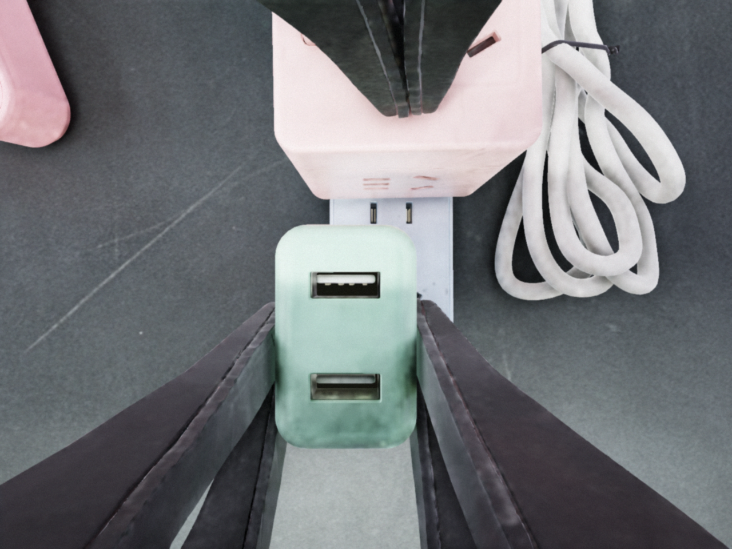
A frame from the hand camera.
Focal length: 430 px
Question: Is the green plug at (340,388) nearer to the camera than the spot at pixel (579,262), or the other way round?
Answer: green plug at (340,388)

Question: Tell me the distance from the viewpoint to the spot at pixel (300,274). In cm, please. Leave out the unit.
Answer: 7.5

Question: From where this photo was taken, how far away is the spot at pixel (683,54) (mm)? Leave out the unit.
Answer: 181

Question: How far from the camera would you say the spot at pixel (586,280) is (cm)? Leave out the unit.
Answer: 15.1

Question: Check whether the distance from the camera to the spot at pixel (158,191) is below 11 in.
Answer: yes

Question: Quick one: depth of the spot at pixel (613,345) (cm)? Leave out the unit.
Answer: 17.7

